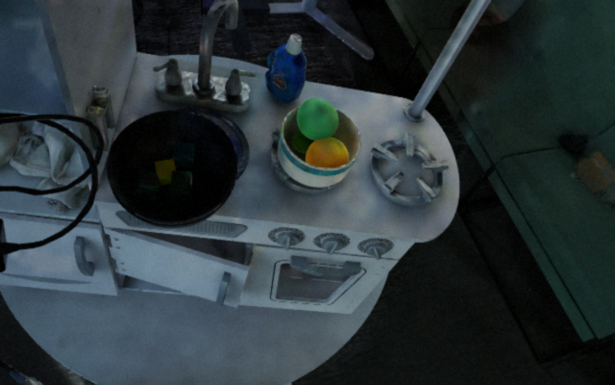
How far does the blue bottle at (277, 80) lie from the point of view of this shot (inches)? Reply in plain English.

The blue bottle at (277, 80) is at a depth of 32.4 inches.

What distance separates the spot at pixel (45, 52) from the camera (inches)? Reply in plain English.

The distance between the lens and the spot at pixel (45, 52) is 23.9 inches.

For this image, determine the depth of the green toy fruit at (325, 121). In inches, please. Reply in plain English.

The z-distance from the camera to the green toy fruit at (325, 121) is 27.7 inches.

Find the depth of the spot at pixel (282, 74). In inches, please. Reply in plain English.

The camera sees the spot at pixel (282, 74) at a depth of 31.7 inches.

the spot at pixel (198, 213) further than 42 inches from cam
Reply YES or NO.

NO

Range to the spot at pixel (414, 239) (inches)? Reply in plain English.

The spot at pixel (414, 239) sits 30.4 inches from the camera.

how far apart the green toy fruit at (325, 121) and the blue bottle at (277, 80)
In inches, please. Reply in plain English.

The direct distance between the green toy fruit at (325, 121) and the blue bottle at (277, 80) works out to 6.6 inches.

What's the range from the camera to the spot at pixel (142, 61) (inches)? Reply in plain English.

The spot at pixel (142, 61) sits 33.1 inches from the camera.

